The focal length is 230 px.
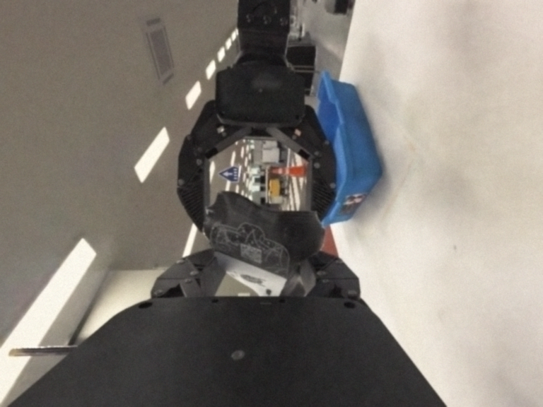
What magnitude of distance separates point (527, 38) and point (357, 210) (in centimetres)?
36.9

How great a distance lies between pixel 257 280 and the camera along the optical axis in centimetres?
18.2

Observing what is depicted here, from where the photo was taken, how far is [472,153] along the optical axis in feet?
0.767

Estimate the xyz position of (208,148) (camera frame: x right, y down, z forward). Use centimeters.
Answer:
(-5.7, -5.1, 20.8)

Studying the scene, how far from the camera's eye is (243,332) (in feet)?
0.199

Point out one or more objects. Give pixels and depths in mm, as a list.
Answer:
- black packet (231,227): 142 mm

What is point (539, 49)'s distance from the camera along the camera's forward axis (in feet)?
0.580

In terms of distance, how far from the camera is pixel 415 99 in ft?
1.058

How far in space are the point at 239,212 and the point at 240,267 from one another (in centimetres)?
4.6

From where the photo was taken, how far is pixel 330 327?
0.063 m

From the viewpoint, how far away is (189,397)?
0.042 metres

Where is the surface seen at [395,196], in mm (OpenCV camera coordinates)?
(202, -12, 371)

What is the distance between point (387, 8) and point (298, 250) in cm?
48.7

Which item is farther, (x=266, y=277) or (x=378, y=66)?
(x=378, y=66)

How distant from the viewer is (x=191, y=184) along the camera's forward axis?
20.8 cm

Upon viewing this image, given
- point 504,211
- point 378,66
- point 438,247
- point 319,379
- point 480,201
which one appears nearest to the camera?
point 319,379

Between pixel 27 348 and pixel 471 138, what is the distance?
2163 millimetres

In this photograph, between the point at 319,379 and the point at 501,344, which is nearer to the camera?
the point at 319,379
